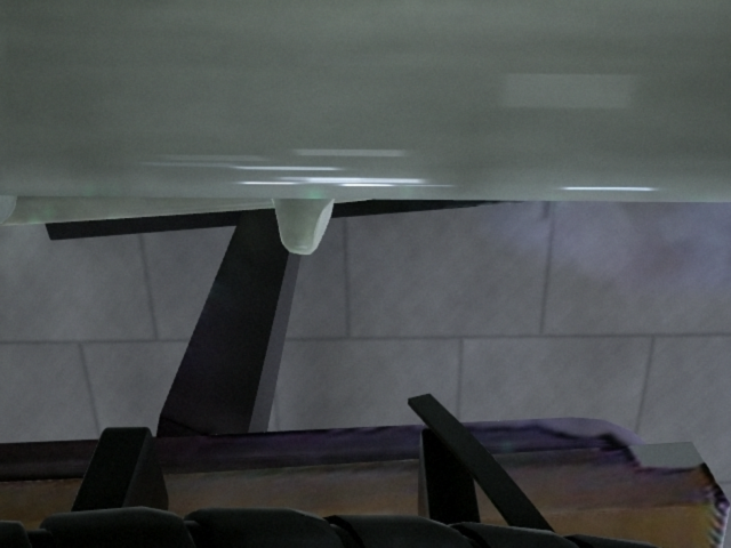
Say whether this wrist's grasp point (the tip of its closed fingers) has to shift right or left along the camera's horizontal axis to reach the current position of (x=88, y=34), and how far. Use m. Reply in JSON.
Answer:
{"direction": "left", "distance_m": 0.023}

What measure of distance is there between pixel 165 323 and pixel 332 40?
113.4 centimetres

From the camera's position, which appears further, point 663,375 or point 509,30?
point 663,375

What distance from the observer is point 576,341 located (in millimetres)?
1192

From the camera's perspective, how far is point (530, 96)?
98mm

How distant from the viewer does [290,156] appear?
0.102m

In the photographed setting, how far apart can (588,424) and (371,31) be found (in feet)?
1.335

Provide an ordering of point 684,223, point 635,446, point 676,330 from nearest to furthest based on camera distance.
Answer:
1. point 635,446
2. point 684,223
3. point 676,330

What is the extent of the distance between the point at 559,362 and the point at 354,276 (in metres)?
0.369

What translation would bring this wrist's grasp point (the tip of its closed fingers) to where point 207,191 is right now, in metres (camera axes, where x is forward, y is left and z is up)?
(-0.019, 0.010, 0.043)

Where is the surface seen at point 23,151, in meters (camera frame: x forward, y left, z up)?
(0.101, 0.047, 0.017)

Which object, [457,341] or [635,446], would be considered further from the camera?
[457,341]

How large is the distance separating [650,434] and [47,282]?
3.374 feet

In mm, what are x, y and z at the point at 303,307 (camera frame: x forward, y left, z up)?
(1165, 98, -53)

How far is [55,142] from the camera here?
10.1 centimetres

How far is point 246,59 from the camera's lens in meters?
0.096

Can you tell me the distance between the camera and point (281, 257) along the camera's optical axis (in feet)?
2.378

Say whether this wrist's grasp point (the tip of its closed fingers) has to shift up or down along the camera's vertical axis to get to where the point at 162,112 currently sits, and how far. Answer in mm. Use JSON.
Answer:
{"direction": "up", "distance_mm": 53}

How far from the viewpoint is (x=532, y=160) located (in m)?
0.102

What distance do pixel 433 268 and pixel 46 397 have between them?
0.687 metres

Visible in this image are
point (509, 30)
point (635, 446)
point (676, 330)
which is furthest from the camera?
point (676, 330)

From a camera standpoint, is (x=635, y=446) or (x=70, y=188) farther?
(x=635, y=446)

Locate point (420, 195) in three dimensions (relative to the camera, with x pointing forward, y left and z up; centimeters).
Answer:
(10.8, -0.8, 1.1)

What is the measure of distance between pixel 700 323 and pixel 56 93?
1.226 m

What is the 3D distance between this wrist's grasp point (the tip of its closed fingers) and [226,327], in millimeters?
466

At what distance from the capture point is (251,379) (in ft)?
1.782

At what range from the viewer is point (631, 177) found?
10.4 cm
